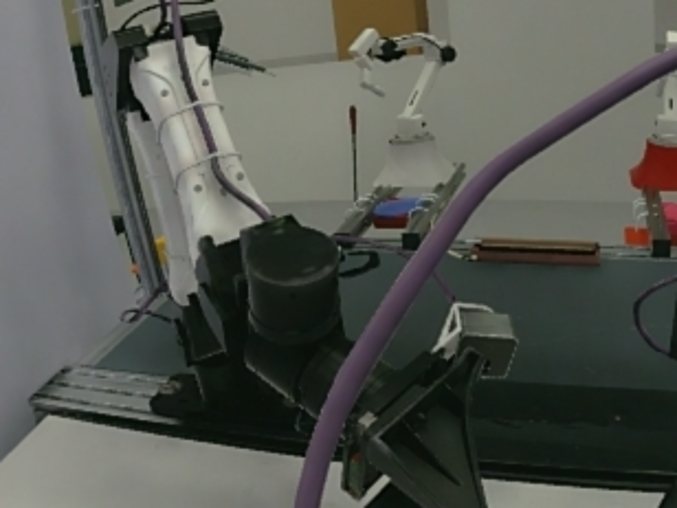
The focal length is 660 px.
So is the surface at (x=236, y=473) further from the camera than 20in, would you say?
yep
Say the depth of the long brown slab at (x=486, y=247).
39.5in
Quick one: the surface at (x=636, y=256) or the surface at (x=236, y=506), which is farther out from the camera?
the surface at (x=636, y=256)
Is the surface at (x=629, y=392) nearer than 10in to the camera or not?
nope
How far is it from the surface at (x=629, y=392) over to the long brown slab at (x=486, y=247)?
15.9in
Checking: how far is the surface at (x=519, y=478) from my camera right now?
22.5in
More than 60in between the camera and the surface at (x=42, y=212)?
nope
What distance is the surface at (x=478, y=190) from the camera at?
6.9in
